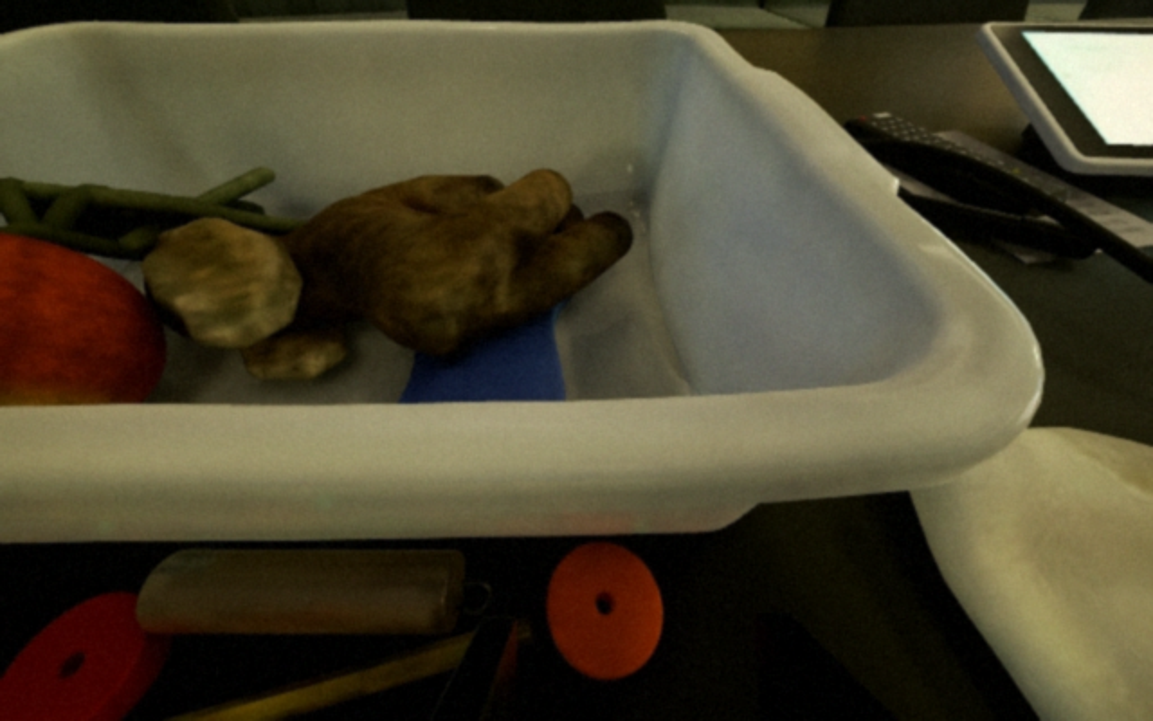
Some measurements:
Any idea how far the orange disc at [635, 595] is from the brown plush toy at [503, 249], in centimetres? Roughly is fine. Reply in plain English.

The estimated distance from the brown plush toy at [503, 249] to the orange disc at [635, 595] is 12 centimetres.

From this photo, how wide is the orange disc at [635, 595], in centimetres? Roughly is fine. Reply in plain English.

The real-world width of the orange disc at [635, 595] is close to 3 centimetres.

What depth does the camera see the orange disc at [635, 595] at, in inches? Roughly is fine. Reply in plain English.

Seen from the camera, the orange disc at [635, 595] lies at a depth of 5 inches.

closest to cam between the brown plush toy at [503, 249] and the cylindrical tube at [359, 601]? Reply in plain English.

Comparing the brown plush toy at [503, 249] and the cylindrical tube at [359, 601], the smaller distance from the camera belongs to the cylindrical tube.

